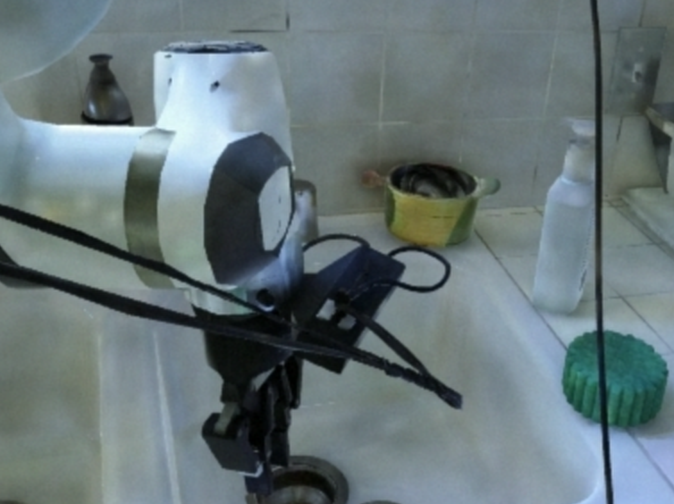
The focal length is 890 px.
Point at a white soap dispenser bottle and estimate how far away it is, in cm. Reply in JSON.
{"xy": [569, 267], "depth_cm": 92.4}
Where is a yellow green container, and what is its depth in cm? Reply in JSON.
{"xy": [458, 227], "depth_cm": 104.4}
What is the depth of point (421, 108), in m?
1.077
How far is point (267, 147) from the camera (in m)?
0.534
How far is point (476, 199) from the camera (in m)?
1.043
